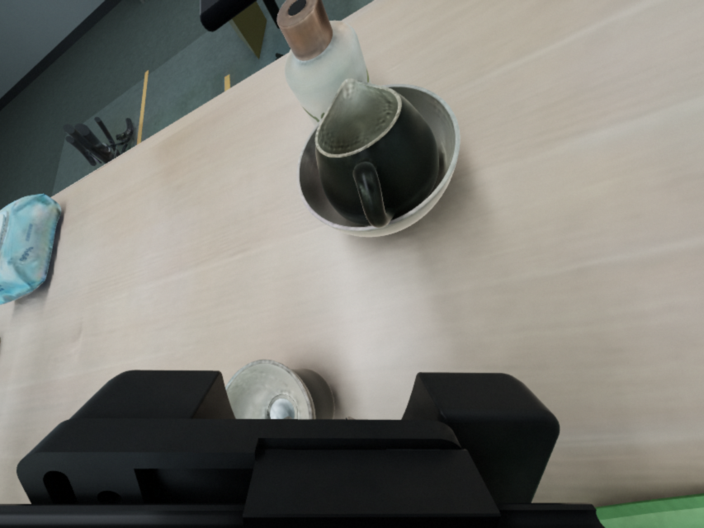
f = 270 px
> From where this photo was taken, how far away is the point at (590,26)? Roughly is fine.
approximately 0.23 m
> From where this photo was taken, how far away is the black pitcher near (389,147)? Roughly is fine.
approximately 0.16 m
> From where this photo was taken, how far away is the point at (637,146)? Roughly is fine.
approximately 0.20 m
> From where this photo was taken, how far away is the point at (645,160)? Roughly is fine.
approximately 0.20 m
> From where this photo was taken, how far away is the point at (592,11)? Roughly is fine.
approximately 0.23 m
